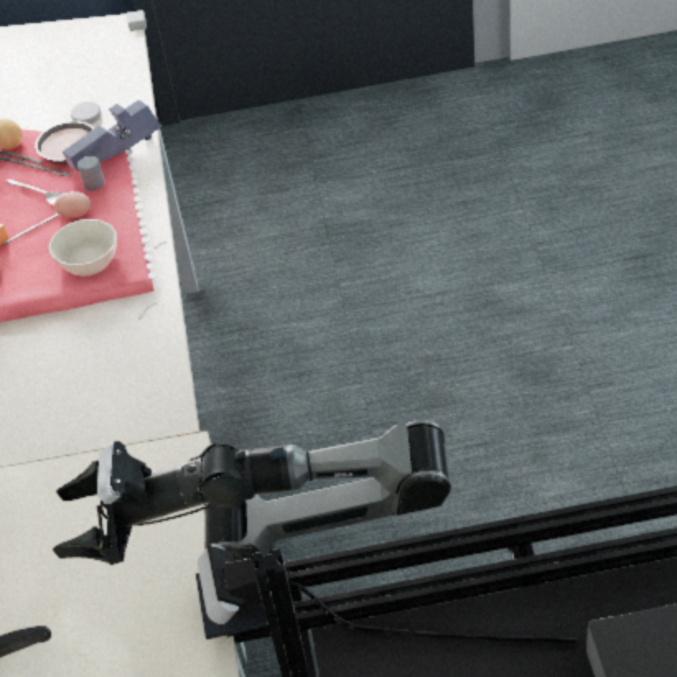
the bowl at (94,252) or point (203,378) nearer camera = bowl at (94,252)
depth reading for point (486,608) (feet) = 6
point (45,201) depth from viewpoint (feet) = 9
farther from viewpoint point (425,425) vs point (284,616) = point (425,425)
